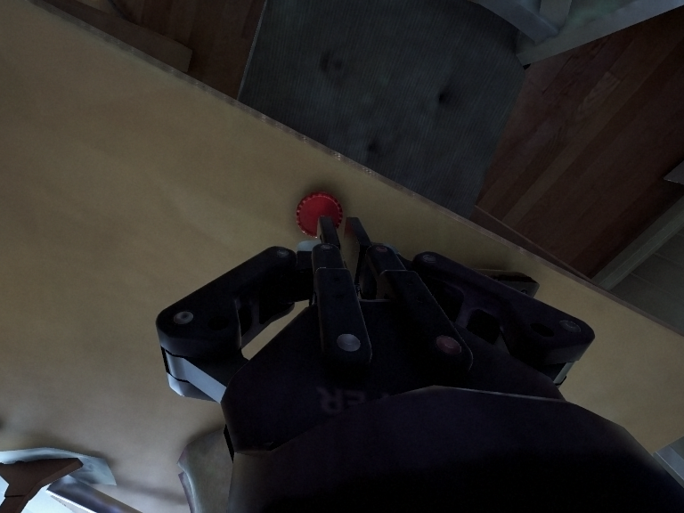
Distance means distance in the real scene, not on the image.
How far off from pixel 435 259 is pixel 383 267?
24 mm

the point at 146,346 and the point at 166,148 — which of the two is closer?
the point at 166,148

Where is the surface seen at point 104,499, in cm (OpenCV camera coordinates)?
(-28.6, 29.0, 32.9)

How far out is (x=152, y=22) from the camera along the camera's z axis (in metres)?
0.693

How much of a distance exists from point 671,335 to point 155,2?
1.072 metres

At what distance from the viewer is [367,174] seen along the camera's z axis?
21.3 cm

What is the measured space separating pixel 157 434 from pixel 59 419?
9.9cm

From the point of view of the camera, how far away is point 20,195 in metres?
0.176

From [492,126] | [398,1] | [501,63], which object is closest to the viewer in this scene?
[398,1]

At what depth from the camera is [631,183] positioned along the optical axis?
1131 millimetres

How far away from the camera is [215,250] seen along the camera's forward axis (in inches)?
8.60

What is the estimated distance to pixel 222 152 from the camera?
18.7 cm

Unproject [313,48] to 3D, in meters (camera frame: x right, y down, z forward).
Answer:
(-0.041, -0.268, 0.393)

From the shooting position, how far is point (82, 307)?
22.3 cm

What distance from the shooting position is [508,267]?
10.48 inches

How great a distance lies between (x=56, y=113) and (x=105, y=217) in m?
0.067

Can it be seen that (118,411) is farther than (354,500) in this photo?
Yes
